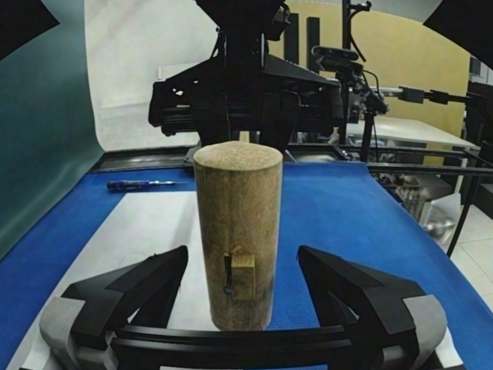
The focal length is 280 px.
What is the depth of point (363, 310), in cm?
8.5
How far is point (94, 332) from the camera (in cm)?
6.9
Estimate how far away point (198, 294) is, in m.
0.270
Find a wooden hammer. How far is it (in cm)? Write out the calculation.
Location: (235, 280)
Endpoints: (200, 231), (278, 231)
Span in the image = 278 − 200 = 78 px
Actual span ≈ 4.0 cm
Depth = focal length × actual span ÷ span in the image = 280 × 4.0 ÷ 78 = 14.4 cm
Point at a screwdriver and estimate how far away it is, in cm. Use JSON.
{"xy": [124, 185], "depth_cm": 53.3}
